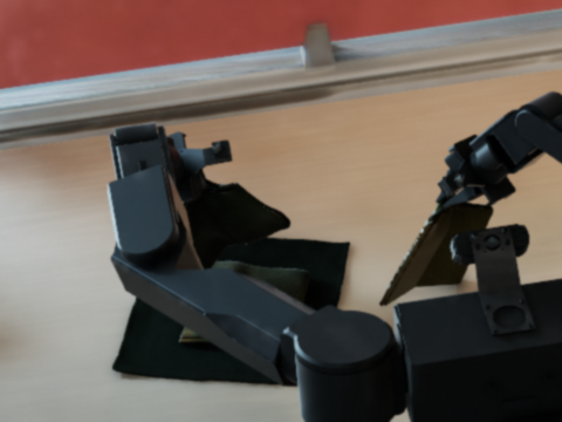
Depth check: which is nearer the camera, pixel (110,249) or pixel (475,236)?
=> Pixel (475,236)
What's the camera depth reading for pixel (32,56)?
=> 4.1m
Work out how far pixel (271,254) is from the camera's viewpoint.
=> 3.9m
How far into the scene is pixel (364,21), counting from the camera?
=> 4.2m
